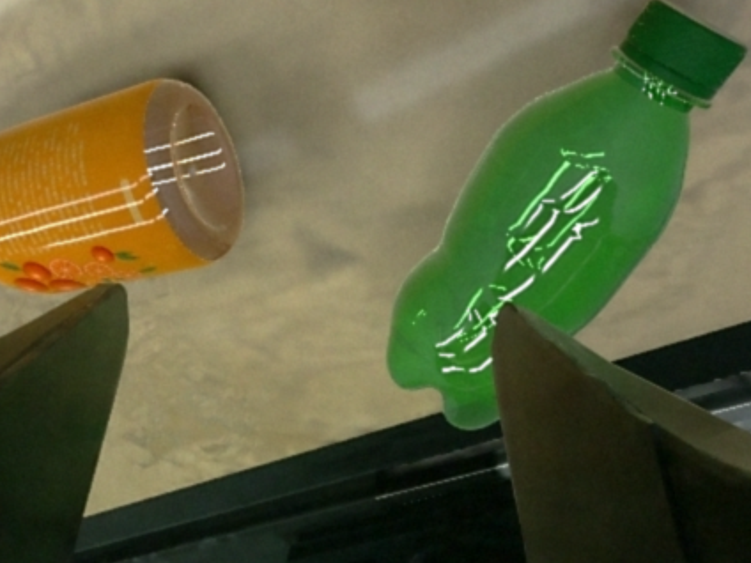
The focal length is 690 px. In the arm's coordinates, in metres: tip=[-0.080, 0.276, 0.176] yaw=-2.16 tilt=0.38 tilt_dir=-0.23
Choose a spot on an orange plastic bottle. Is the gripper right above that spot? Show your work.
Orange plastic bottle: pixel (38, 222)
Spot straight below the gripper: (365, 92)
Offset right in the image: about -0.096 m
Offset up in the image: about -0.031 m
Image right, in the arm's axes = (cos(yaw), sin(yaw)) = (cos(-2.16), sin(-2.16)) = (-0.556, -0.831)
Image up, in the arm's axes = (-sin(yaw), cos(yaw)) = (0.831, -0.556)
Move = offset right * image right + offset up * image up = -0.096 * (-0.556, -0.831) + (-0.031) * (0.831, -0.556) = (0.028, 0.097) m
Goal = tip + move = (-0.080, 0.276) + (0.028, 0.097) = (-0.052, 0.373) m
Distance to move = sqrt(0.028^2 + 0.097^2) = 0.101 m
Lined up (within 0.02 m)? 0.101 >= 0.02, so no
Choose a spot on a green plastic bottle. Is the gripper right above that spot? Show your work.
Green plastic bottle: pixel (601, 185)
Spot straight below the gripper: (365, 92)
Offset right in the image: about 0.070 m
Offset up in the image: about 0.002 m
Image right, in the arm's axes = (cos(yaw), sin(yaw)) = (cos(-2.16), sin(-2.16)) = (-0.556, -0.831)
Image up, in the arm's axes = (-sin(yaw), cos(yaw)) = (0.831, -0.556)
Move = offset right * image right + offset up * image up = 0.070 * (-0.556, -0.831) + 0.002 * (0.831, -0.556) = (-0.037, -0.059) m
Goal = tip + move = (-0.080, 0.276) + (-0.037, -0.059) = (-0.117, 0.217) m
Distance to move = sqrt((-0.037)^2 + (-0.059)^2) = 0.070 m
Lined up (within 0.02 m)? 0.070 >= 0.02, so no
